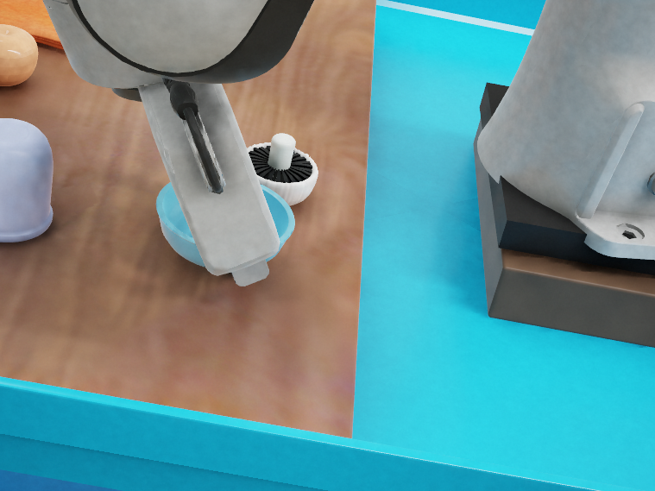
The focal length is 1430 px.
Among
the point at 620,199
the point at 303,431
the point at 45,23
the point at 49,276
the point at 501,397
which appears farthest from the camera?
the point at 45,23

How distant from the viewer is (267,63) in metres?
0.518

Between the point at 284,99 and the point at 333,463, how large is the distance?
0.337 metres

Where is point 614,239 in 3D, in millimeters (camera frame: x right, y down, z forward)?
(162, -3, 810)

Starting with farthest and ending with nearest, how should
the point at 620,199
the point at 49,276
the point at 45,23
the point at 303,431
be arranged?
the point at 45,23 > the point at 620,199 > the point at 49,276 > the point at 303,431

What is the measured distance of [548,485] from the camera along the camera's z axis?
0.642m

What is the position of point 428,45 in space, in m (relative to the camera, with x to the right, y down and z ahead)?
(0.079, -0.157, 1.122)

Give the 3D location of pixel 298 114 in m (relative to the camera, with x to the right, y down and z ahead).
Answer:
(-0.019, -0.083, 0.905)

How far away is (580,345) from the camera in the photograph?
826mm

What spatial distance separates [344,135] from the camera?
0.894m

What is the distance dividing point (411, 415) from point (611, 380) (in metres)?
0.130

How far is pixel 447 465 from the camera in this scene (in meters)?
0.639

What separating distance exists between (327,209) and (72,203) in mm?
145

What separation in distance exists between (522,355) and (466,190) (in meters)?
0.172

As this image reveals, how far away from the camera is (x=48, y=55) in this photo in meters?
0.905

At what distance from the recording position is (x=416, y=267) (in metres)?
0.860

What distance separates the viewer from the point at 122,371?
668 millimetres

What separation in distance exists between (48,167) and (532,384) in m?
0.285

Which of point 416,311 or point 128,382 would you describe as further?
point 416,311

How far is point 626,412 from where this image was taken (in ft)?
2.566

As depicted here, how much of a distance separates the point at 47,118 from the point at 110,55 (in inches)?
8.62

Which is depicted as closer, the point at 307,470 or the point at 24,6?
the point at 307,470

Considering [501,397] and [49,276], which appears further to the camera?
[501,397]
